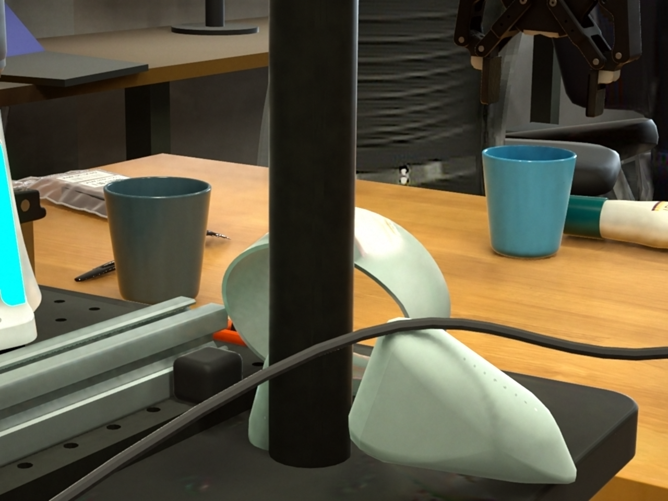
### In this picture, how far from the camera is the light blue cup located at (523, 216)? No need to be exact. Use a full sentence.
The distance from the camera to the light blue cup located at (523, 216) is 116 cm.

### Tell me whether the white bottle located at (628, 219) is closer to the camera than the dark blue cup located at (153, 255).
No

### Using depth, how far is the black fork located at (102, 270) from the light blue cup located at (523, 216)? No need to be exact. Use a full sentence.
The actual distance between the black fork located at (102, 270) and the light blue cup located at (523, 216) is close to 34 cm.

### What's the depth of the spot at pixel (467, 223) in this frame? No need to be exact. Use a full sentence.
From where the picture was taken, the spot at pixel (467, 223) is about 130 cm away.

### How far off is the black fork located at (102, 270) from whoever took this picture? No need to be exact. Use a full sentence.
Along the camera's viewing axis, the black fork located at (102, 270) is 111 cm out.

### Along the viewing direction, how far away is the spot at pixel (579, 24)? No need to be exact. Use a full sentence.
The spot at pixel (579, 24) lies at roughly 112 cm from the camera.

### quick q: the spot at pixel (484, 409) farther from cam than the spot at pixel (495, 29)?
No

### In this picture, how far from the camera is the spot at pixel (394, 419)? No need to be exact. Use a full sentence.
The distance from the camera to the spot at pixel (394, 419) comes out to 51 cm.

